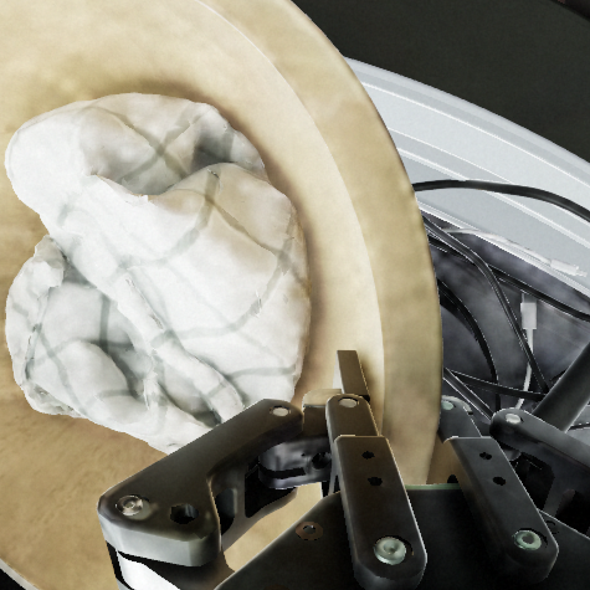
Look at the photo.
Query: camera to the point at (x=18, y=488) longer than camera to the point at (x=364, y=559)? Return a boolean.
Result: True
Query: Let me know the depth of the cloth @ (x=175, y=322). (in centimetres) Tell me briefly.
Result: Close to 20.7cm.
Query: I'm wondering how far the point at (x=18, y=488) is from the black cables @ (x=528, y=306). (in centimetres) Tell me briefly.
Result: Around 35.7cm, point to point.
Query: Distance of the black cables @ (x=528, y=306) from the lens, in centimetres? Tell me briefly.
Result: 31.0cm or so.
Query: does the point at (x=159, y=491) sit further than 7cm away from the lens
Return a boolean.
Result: True
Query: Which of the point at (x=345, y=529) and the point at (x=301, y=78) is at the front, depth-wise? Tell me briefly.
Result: The point at (x=345, y=529), by the look of it.
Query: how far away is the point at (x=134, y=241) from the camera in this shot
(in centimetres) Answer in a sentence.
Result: That's 16.6cm.
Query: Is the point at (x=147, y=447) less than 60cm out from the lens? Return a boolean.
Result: True
